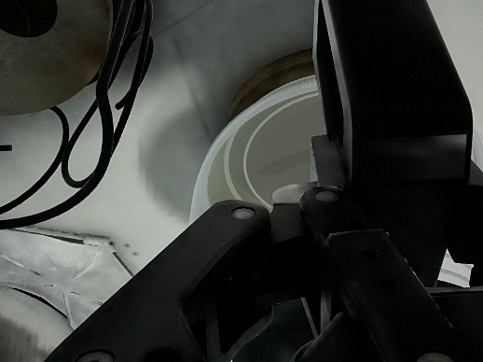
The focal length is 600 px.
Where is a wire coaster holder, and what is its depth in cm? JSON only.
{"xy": [103, 83], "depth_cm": 16.9}
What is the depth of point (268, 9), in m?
0.243
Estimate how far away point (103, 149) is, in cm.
18.2
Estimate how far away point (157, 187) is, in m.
0.314
